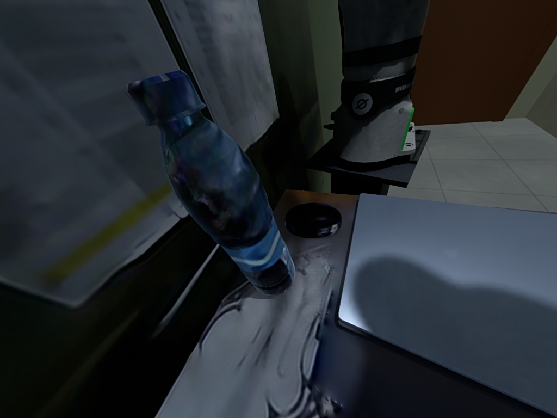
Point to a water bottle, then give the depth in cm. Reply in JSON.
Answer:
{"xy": [215, 192], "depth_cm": 10.4}

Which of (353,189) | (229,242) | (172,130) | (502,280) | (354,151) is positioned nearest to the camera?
(172,130)

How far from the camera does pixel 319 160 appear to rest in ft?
1.467

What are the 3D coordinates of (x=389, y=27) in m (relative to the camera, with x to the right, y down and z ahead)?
(0.152, -0.249, 0.232)

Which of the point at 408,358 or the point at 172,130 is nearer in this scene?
the point at 172,130

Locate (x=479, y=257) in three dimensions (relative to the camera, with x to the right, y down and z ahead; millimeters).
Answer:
(228, 55, 193)

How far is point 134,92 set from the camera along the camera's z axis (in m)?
0.078

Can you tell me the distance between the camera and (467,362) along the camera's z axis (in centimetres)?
13.9

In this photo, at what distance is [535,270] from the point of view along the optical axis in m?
0.173

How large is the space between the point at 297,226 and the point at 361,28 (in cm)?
30.5

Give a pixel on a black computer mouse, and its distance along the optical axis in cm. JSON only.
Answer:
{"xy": [304, 227], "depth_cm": 26.5}

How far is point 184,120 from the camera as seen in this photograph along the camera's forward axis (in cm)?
9.1

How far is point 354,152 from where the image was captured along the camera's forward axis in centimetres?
35.6

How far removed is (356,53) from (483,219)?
30.1 cm

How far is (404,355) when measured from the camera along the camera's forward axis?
154 millimetres

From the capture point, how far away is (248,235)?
13.5cm

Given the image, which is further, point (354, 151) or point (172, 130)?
point (354, 151)

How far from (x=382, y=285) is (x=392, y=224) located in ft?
0.318

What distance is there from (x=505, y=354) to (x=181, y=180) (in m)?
0.278
